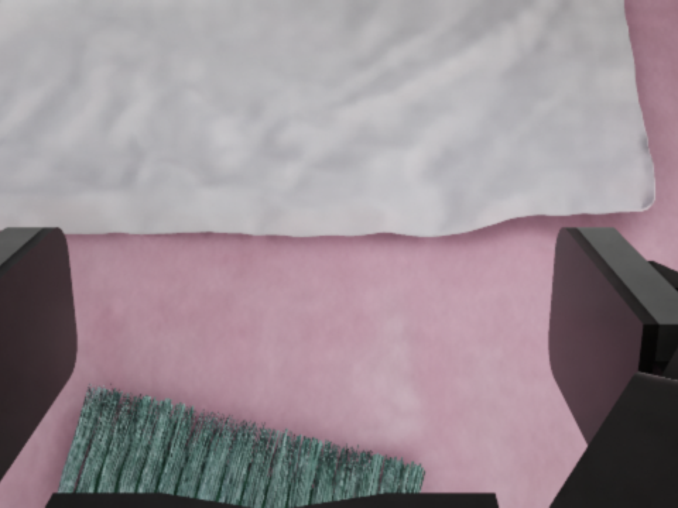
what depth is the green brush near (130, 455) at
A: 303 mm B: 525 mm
A
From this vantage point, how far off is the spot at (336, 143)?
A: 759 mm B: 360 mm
B
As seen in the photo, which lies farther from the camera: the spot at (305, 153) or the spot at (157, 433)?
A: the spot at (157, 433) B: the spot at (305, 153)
B
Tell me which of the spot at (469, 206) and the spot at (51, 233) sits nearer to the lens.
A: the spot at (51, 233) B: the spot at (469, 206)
A
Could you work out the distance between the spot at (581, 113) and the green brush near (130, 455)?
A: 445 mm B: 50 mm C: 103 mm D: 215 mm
D
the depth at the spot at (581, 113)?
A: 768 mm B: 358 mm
B
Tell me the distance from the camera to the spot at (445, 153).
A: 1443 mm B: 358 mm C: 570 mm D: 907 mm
B
